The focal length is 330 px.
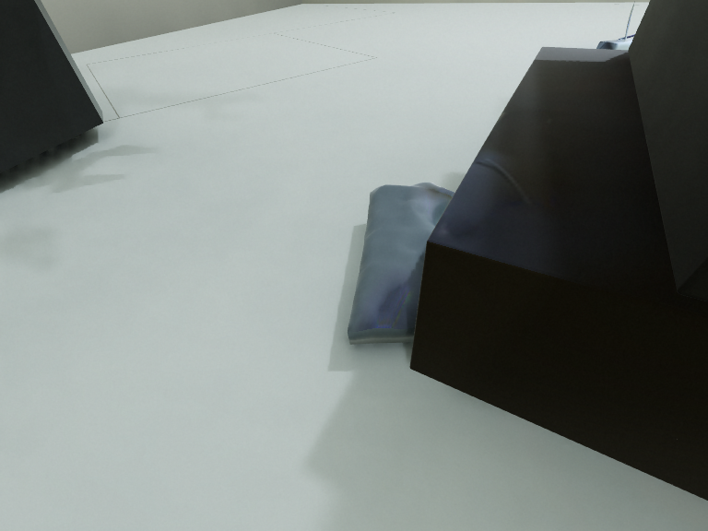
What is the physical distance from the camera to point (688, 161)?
0.566 feet

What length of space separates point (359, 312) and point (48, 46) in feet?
2.40

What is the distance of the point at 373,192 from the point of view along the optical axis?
397mm

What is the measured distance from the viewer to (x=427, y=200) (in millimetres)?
354

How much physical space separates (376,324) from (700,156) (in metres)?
0.21

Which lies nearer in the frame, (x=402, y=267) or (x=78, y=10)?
(x=402, y=267)

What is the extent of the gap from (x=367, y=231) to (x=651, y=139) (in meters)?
0.24

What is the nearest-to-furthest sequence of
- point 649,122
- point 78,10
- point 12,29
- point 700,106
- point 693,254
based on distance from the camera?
point 693,254 < point 700,106 < point 649,122 < point 12,29 < point 78,10

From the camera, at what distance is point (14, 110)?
1.725 ft

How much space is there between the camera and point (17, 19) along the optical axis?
0.52 meters

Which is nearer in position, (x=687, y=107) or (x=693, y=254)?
(x=693, y=254)

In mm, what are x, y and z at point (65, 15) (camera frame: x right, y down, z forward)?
(-1233, -1071, 1394)

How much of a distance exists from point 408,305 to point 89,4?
2.08 metres

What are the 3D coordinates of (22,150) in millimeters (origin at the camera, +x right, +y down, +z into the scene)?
(-553, -191, 543)

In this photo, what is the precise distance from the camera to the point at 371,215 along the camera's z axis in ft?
1.18

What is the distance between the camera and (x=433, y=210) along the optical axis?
1.143ft

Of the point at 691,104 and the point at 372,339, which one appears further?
the point at 372,339

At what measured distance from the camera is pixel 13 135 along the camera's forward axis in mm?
529

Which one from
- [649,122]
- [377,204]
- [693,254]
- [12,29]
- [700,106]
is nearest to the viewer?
[693,254]

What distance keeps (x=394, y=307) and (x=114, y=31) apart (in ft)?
6.88

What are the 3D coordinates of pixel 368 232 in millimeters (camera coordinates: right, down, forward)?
(15, -34, 342)

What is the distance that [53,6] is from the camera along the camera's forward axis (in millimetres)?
1355
